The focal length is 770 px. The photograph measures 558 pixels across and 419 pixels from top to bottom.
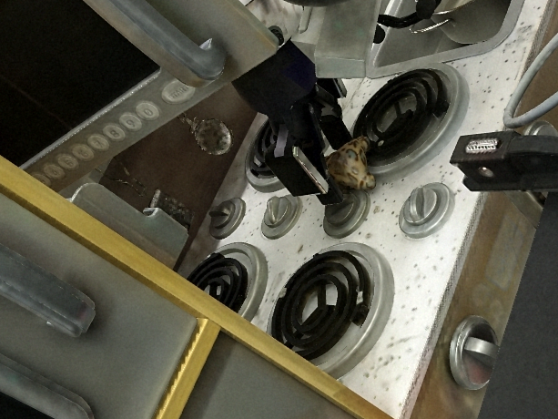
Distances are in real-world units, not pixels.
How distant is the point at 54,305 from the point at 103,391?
71mm

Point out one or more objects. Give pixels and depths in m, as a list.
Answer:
- hob knob (414,210): 0.634 m
- hanging utensil (213,133): 0.858 m

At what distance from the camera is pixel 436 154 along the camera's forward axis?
684 mm

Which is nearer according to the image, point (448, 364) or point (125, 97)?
point (125, 97)

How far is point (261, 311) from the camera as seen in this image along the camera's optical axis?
735mm

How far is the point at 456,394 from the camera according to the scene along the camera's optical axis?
602 mm

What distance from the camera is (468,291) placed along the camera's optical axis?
2.019 ft

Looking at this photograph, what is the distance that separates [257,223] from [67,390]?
44.9 cm

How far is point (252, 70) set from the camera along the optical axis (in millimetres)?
597

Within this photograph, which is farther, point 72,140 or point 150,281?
point 72,140

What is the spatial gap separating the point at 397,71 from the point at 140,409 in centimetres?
49.3

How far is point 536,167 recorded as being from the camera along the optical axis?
1.179ft

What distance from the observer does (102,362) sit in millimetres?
410

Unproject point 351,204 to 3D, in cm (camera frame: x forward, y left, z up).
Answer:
(71.0, -6.7, 0.5)

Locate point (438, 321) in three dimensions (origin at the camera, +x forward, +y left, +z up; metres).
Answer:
(0.585, -0.120, -0.084)

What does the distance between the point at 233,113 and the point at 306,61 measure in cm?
34.3

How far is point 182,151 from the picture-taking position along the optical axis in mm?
898

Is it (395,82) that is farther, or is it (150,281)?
(395,82)
